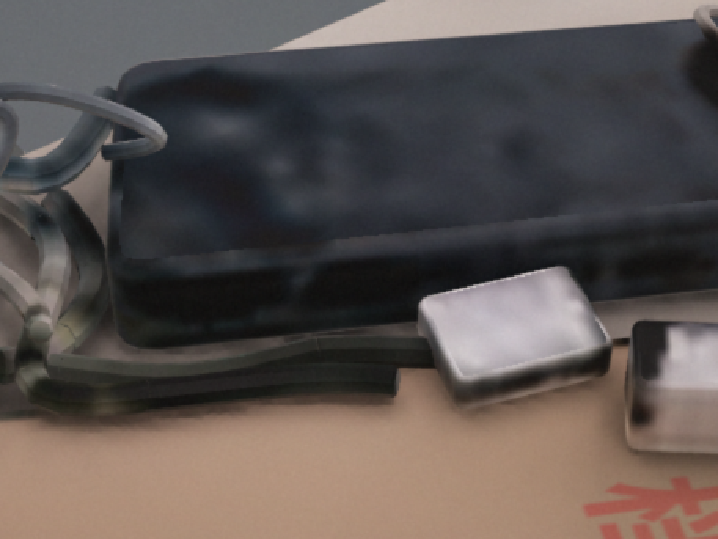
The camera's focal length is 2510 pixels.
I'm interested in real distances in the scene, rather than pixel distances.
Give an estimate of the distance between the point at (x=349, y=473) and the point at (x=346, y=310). 6.7cm
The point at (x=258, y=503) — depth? 73.4cm
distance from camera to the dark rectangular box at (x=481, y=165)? 79.8cm
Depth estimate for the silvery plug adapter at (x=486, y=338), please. 76.2cm
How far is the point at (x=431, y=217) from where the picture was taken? 78.1cm
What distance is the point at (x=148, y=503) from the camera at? 73.3cm
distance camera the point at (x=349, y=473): 74.3cm
